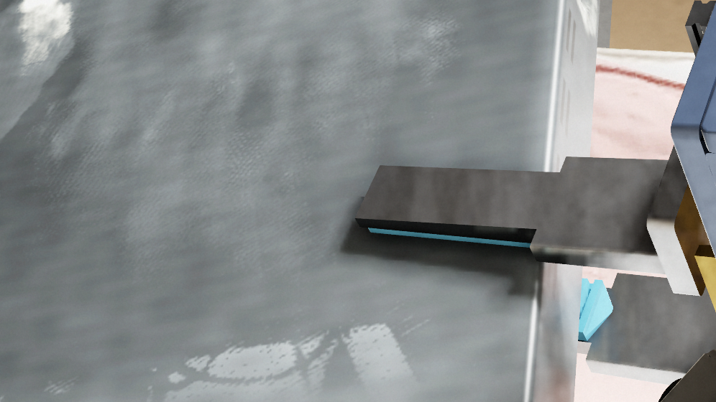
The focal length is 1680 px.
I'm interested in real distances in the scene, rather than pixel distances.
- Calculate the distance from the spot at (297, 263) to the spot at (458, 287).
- 46 mm.
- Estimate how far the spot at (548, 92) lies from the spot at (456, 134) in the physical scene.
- 25 mm.
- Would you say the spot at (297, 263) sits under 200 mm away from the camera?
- No.
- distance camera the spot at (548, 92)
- 423 mm.
